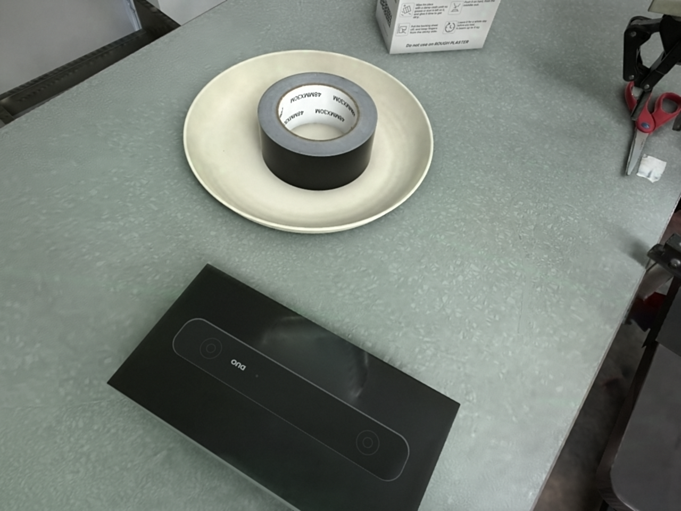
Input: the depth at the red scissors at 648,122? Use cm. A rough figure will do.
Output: Roughly 55 centimetres from the viewpoint.
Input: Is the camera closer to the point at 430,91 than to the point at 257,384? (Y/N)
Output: N
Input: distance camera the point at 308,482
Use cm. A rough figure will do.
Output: 26 centimetres from the camera.
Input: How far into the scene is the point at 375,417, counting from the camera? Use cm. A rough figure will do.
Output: The camera is 29 centimetres from the point at 375,417.
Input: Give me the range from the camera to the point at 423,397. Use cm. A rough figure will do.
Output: I'd estimate 29 centimetres.
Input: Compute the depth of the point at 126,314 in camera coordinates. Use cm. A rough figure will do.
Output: The depth is 39 centimetres.
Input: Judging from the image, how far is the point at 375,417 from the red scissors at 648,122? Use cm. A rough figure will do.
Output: Around 50 centimetres.
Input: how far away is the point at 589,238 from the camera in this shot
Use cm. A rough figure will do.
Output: About 46 centimetres from the camera.
